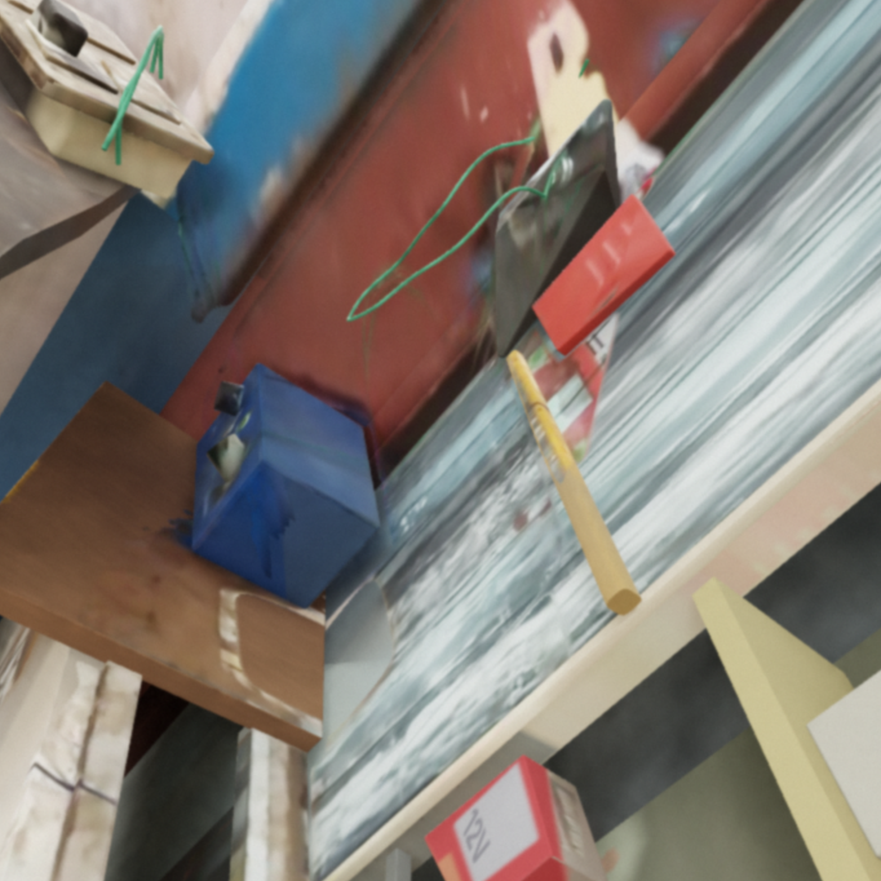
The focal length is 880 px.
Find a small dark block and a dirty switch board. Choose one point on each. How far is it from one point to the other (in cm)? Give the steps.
Small dark block: at (51, 20), depth ≈ 55.6 cm
Dirty switch board: at (106, 101), depth ≈ 56.7 cm
Gap in the image plane ≈ 5.7 cm
Depth gap = 56.7 - 55.6 = 1.1 cm
Distance = √(gap in the image plane² + depth gap²) = √(5.7² + 1.1²) = 5.8 cm
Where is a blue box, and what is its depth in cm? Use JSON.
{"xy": [261, 450], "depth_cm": 72.0}
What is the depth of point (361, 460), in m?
0.83
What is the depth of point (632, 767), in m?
0.69
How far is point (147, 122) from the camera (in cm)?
59.2
